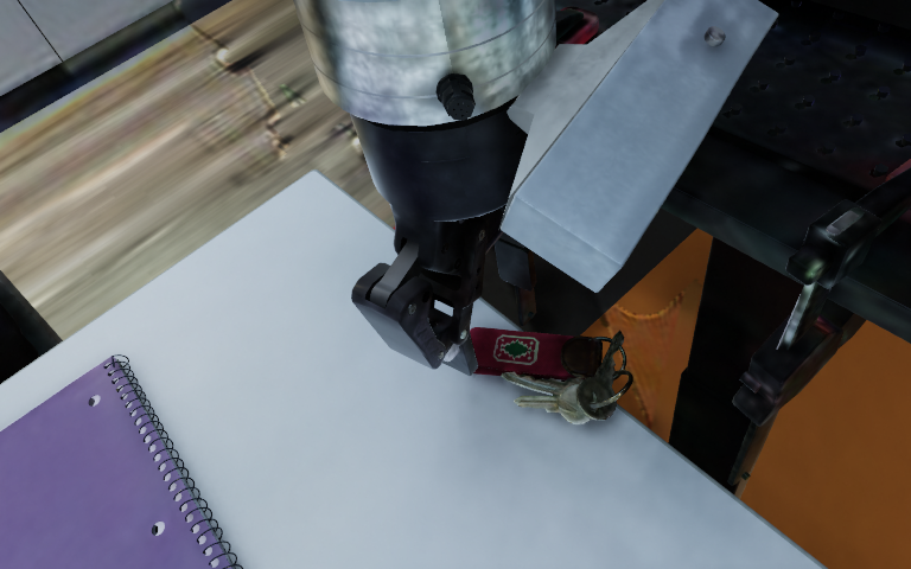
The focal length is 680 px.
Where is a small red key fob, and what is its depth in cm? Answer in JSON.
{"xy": [596, 403], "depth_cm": 37.5}
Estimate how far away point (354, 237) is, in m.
0.51
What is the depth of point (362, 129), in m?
0.25
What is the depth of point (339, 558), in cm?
36.2
